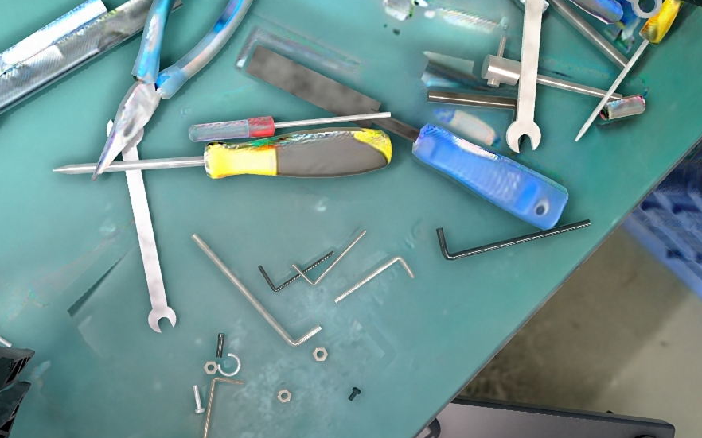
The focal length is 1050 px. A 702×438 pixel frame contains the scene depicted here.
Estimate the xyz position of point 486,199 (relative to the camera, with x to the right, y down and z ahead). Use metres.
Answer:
(0.088, -0.013, 0.682)

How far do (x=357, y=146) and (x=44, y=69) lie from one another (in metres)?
0.193

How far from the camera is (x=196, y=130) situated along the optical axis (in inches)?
25.72

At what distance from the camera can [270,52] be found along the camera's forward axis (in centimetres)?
66.2

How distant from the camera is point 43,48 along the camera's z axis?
24.98 inches

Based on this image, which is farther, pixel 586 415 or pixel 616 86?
pixel 586 415

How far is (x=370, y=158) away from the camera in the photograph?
25.67 inches

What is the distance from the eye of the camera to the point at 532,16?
0.676 metres

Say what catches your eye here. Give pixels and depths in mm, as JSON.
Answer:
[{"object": "silver metal cylinder", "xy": [494, 70], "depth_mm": 676}, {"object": "blue handled needle nose pliers", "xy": [145, 64], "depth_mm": 633}, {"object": "silver open end wrench", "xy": [151, 264], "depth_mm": 660}]

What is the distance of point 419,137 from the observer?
66.9 centimetres

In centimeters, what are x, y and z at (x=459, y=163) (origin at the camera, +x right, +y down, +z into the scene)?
(6.9, -3.5, 66.9)

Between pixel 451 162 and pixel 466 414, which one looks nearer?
pixel 451 162

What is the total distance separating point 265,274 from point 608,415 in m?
0.898

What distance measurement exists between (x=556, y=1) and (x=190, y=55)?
0.239 m

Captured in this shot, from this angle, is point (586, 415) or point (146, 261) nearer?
point (146, 261)

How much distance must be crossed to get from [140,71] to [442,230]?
0.216 metres

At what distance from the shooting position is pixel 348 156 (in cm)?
64.8

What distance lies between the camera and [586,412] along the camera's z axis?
4.716 feet
